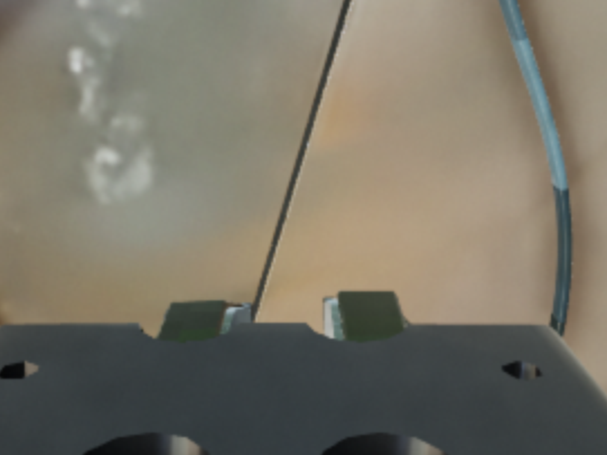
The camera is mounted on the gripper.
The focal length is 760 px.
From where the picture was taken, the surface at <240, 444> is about 3 centimeters away.
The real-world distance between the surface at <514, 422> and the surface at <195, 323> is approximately 6 centimeters.
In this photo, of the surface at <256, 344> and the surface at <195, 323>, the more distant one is the surface at <195, 323>.
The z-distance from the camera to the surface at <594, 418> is 4 centimeters.
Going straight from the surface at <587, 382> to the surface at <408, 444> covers 1 centimeter.
